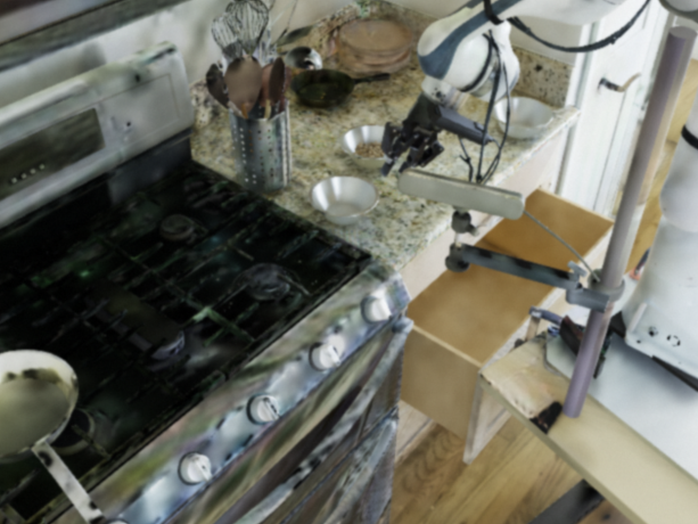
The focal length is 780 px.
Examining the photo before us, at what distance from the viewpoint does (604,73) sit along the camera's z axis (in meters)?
2.026

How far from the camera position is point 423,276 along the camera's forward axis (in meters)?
1.637

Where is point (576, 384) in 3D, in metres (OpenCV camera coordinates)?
(0.374, 0.201, 1.277)

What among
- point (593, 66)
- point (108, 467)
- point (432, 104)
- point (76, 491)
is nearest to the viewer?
point (76, 491)

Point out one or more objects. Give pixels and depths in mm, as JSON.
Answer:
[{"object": "brown round board", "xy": [396, 41], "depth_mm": 2018}, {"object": "black stove cooktop", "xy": [77, 231], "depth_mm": 1515}, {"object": "silver metal bowl", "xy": [335, 195], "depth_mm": 1615}, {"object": "dark utensil", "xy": [215, 90], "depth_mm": 1502}]

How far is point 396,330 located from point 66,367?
58.1 cm

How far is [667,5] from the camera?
1037 mm

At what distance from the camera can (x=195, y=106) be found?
70.33 inches

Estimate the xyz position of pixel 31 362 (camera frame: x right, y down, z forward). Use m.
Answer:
(-0.486, 0.154, 1.201)

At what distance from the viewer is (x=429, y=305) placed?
79.80 inches

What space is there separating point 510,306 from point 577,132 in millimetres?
486

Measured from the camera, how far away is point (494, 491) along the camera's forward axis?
2143 millimetres

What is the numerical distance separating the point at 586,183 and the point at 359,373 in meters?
1.244

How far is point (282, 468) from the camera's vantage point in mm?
1355

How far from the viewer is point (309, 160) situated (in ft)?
5.700

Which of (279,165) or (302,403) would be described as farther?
(279,165)

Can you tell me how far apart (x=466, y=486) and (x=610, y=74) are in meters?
1.171

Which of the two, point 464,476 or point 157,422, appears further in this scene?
point 464,476
